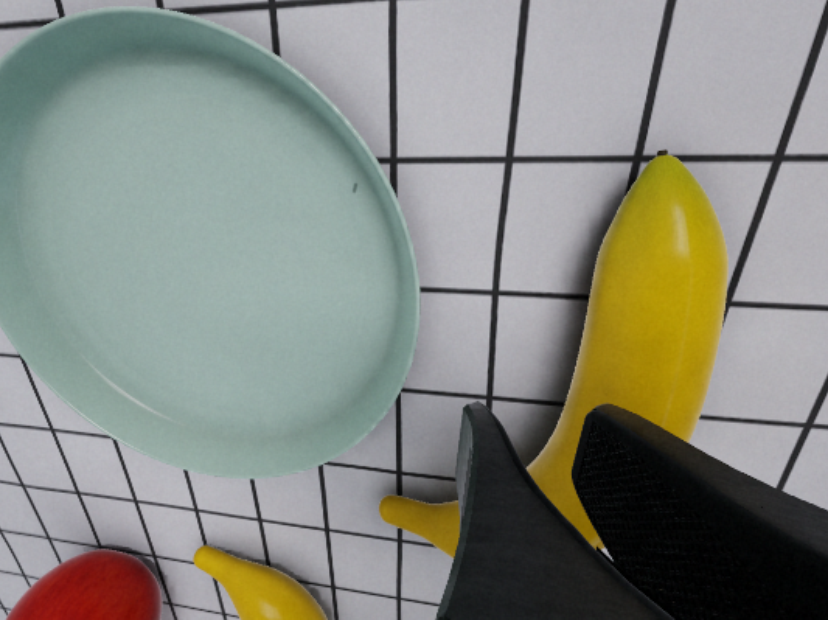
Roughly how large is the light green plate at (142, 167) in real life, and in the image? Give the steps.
Physical span: about 18.7 cm
Opposite edges: (1, 56), (374, 428)
Apparent span = sqrt((374 - 1)^2 + (428 - 56)^2) = 527 px
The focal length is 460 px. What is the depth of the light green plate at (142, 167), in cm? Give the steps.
Distance = focal length * physical span / apparent span = 460 * 18.7 / 527 = 16.3 cm
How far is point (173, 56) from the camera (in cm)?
15.6
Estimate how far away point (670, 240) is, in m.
0.128
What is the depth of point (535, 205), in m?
0.160
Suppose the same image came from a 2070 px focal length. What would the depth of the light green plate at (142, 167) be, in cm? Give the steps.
Distance = focal length * physical span / apparent span = 2070 * 18.7 / 527 = 73.5 cm
